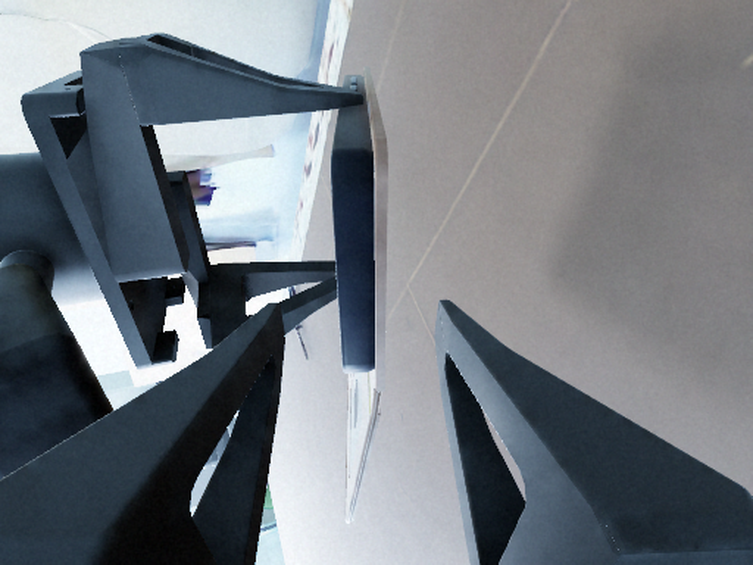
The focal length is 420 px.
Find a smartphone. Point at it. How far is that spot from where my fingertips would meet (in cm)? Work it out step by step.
Where the fingertips would meet: at (360, 318), depth ≈ 11.8 cm
Smartphone: at (358, 265), depth ≈ 11.8 cm
Forward = object depth - fingertip depth = 11.8 - 11.8 = 0.0 cm
Right of the fingertips ≈ -0.1 cm
Down from the fingertips ≈ -1.5 cm
Straight-line distance = √(forward² + right² + down²) = √(0.0² + (-0.1)² + (-1.5)²) = 1.5 cm
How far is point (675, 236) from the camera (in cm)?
27.5
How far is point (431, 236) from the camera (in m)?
0.543
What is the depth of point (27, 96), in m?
0.112
